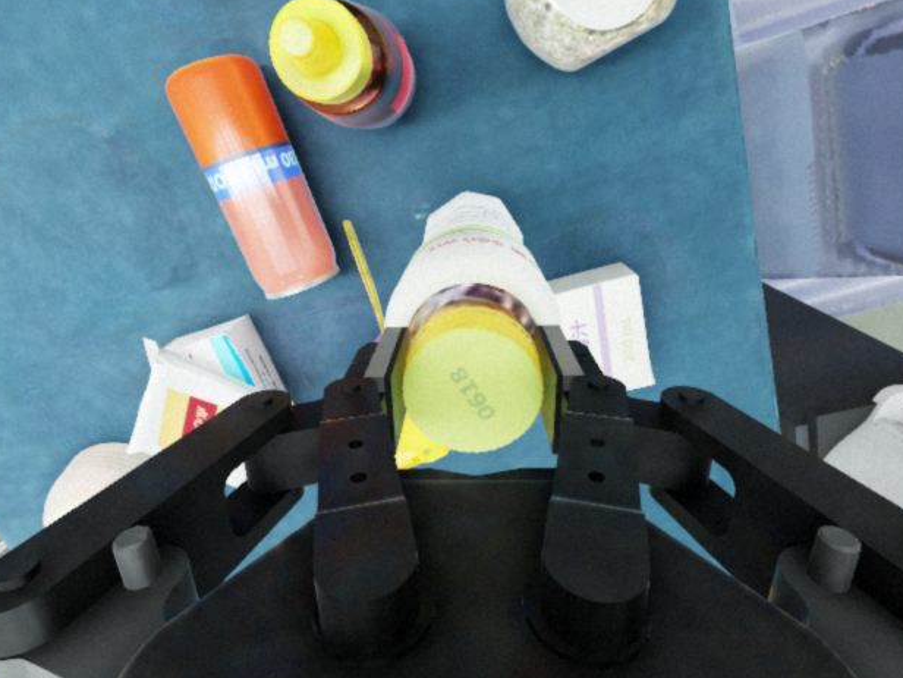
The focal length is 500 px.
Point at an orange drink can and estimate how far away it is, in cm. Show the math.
Pixel: (261, 209)
Endpoints: (212, 193), (294, 154)
Span in pixels = √((294 − 212)² + (193 − 154)²) = 91 px
Actual span ≈ 5.6 cm
Depth = focal length × actual span / span in pixels = 500 × 5.6 / 91 = 30.8 cm
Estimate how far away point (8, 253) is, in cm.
38.2
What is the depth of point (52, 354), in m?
0.411
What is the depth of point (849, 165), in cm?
46.9
